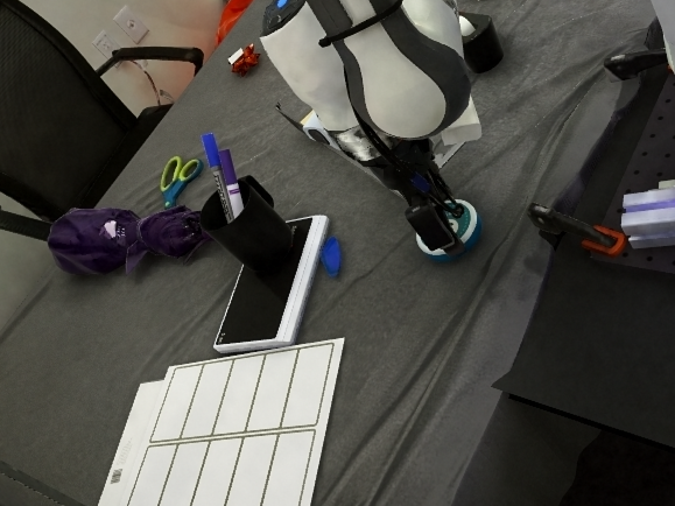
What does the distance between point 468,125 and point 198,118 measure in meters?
0.821

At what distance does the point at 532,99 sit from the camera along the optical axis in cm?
101.2

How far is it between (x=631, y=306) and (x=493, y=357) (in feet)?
0.476

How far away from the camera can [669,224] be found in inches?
29.01

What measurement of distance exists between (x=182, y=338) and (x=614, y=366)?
0.604 metres

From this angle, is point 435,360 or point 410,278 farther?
point 410,278

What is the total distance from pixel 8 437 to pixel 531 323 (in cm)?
79.9

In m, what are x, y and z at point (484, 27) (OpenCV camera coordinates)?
(0.196, -0.301, 1.047)

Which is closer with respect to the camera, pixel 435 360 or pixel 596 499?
pixel 435 360

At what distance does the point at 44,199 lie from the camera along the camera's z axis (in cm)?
207.6

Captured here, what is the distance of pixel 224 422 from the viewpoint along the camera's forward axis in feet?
3.226

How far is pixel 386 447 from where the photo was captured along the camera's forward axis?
0.840 metres

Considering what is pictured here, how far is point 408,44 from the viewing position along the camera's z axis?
61.7cm

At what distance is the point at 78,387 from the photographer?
1194mm

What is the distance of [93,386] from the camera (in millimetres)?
1176

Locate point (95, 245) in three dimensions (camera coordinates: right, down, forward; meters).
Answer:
(-0.379, -0.014, 1.295)

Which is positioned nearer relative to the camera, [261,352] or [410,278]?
[410,278]
